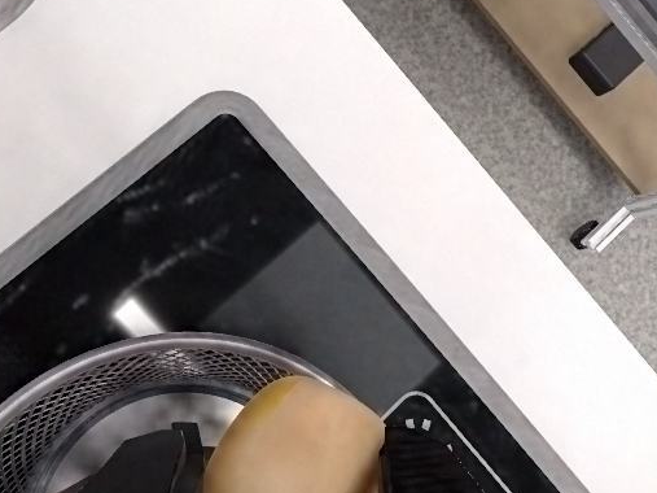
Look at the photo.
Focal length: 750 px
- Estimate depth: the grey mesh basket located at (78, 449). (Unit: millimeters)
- 201 millimeters
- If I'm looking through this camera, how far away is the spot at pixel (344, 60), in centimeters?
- 23 centimeters
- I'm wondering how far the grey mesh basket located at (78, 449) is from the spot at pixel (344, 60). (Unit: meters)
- 0.14 meters
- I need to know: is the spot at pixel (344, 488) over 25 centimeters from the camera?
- No
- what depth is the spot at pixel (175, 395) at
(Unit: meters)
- 0.21 meters
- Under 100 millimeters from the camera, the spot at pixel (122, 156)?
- No
